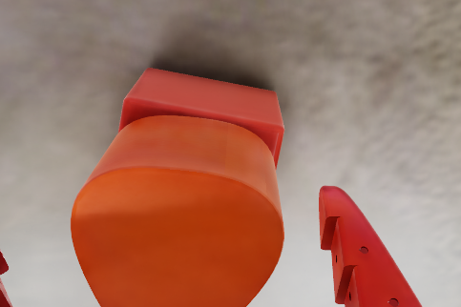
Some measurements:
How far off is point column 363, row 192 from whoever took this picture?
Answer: 19.0 centimeters
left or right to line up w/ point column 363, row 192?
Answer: right
